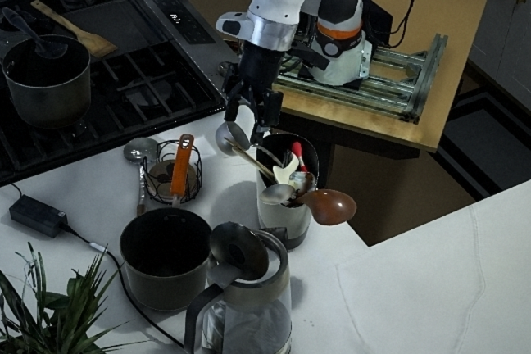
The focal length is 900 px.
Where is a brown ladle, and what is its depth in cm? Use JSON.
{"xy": [342, 205], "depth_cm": 154.5}
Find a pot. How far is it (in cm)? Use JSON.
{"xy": [157, 238], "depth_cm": 171.4}
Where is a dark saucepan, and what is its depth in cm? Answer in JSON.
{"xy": [48, 93], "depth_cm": 187.1}
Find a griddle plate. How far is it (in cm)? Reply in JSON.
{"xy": [135, 23], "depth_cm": 226.7}
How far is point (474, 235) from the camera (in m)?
1.769
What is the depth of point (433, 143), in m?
2.273
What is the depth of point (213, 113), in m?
2.042
